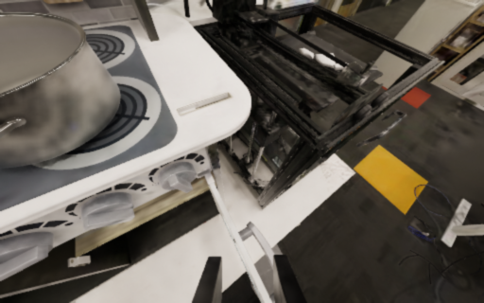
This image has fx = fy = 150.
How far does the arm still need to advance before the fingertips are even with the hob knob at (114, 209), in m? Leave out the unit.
0.069

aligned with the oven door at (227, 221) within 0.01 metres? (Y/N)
N

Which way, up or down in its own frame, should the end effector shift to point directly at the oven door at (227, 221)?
down

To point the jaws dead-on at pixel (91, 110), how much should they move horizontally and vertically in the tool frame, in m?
0.116 left, 0.100 up

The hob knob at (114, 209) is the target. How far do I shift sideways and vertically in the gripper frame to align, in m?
0.130 left, 0.015 up

